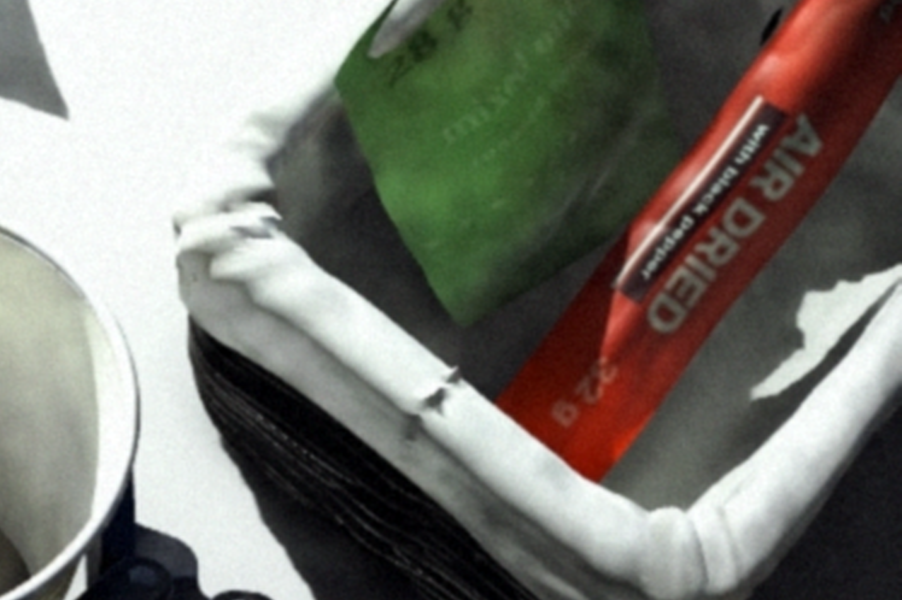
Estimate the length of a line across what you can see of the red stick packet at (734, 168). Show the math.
True size ≈ 3.0 cm
Edges: (697, 140), (803, 220)
Apparent size = √((803 - 697)² + (220 - 140)²) = 133 px
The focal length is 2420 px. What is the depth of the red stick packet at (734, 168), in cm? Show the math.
Distance = focal length · true size / apparent size = 2420 · 3.0 / 133 = 54.6 cm
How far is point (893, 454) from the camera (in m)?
0.59
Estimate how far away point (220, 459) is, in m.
0.57
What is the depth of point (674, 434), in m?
0.57
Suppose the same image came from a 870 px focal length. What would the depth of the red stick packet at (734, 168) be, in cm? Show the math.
Distance = focal length · true size / apparent size = 870 · 3.0 / 133 = 19.6 cm
